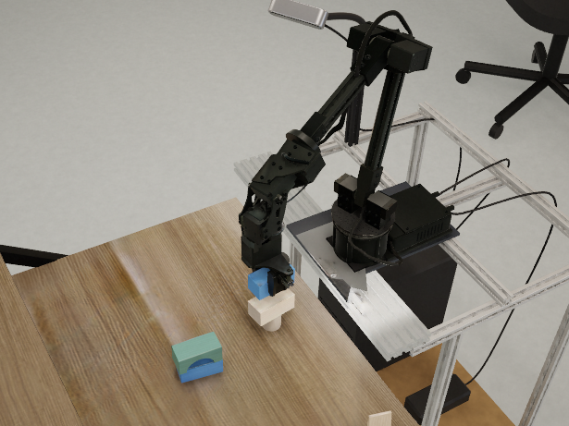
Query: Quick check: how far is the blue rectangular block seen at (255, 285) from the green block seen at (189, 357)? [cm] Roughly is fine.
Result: A string stretched from the blue rectangular block seen at (255, 285) to the green block seen at (189, 357) would measure 13 cm.
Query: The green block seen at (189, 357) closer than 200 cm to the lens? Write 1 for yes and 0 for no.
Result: 1
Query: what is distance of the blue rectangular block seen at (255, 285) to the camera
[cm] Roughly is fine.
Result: The camera is separated from the blue rectangular block seen at (255, 285) by 104 cm.
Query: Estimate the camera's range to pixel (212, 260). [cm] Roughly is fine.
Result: The depth at pixel (212, 260) is 122 cm.
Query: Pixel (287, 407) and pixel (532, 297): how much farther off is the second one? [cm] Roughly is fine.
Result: Pixel (532, 297) is more remote from the camera than pixel (287, 407) by 21 cm.
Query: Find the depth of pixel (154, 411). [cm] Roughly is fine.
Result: Looking through the camera, pixel (154, 411) is about 101 cm away.
